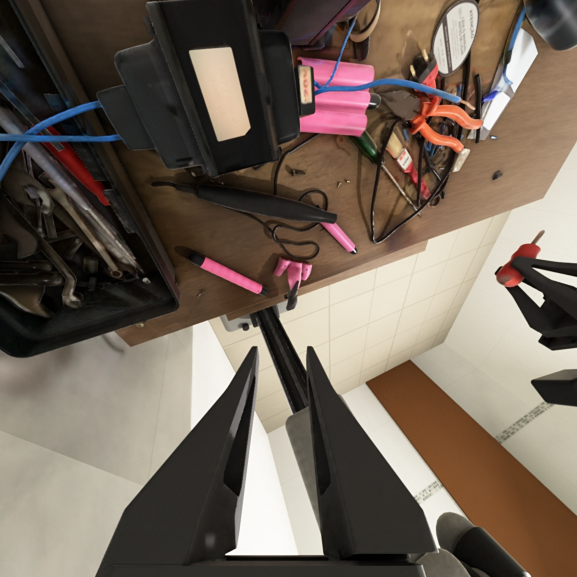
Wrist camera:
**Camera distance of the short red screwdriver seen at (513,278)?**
226 millimetres

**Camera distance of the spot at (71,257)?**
257 millimetres

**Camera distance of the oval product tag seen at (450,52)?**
292 millimetres

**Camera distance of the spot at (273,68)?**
157 millimetres

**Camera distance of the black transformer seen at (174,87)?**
141 millimetres

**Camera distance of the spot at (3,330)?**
202 millimetres

